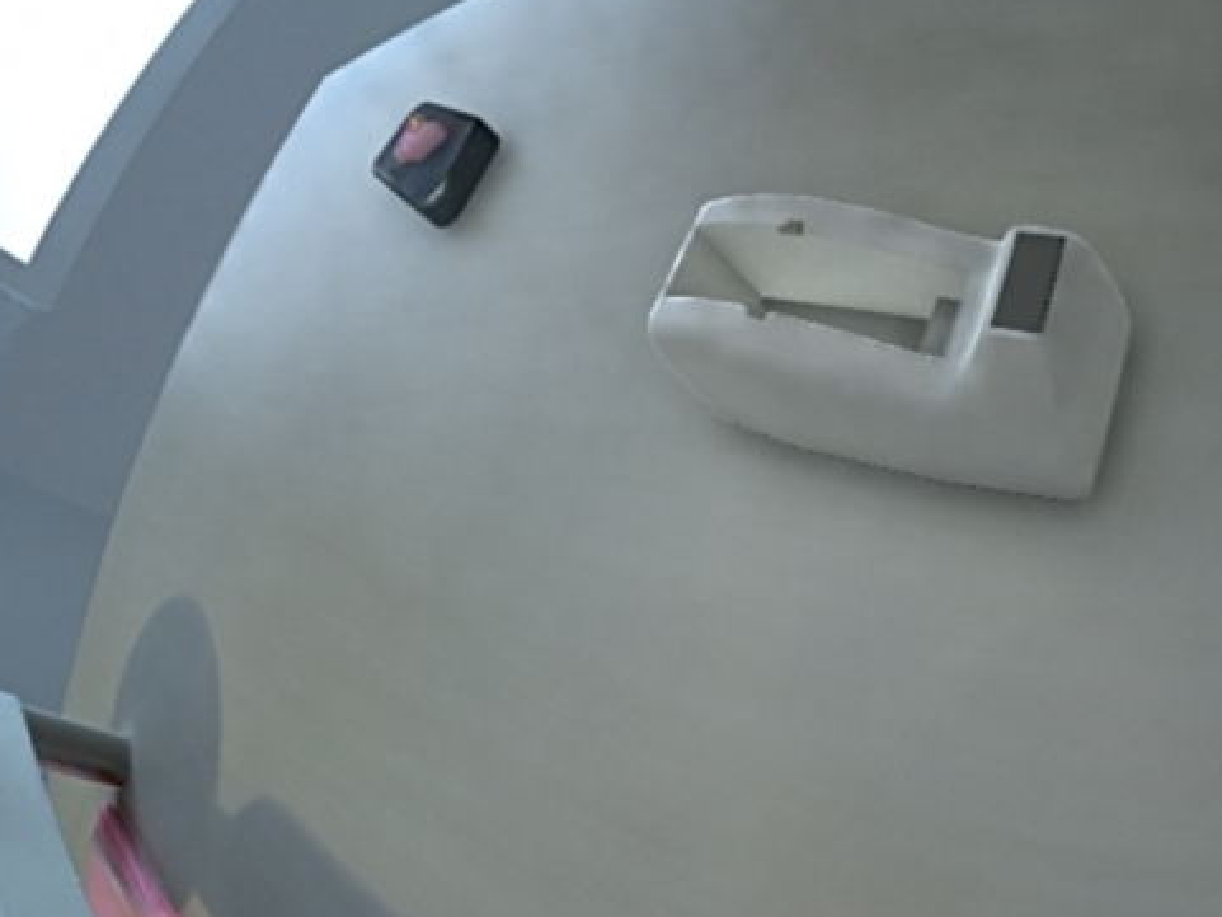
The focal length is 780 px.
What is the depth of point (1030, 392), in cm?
13.6
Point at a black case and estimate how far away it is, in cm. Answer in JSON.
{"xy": [450, 171], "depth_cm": 35.5}
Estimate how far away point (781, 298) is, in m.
0.218
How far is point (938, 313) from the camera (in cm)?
17.5
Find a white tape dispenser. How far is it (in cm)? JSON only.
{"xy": [821, 364], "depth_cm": 16.4}
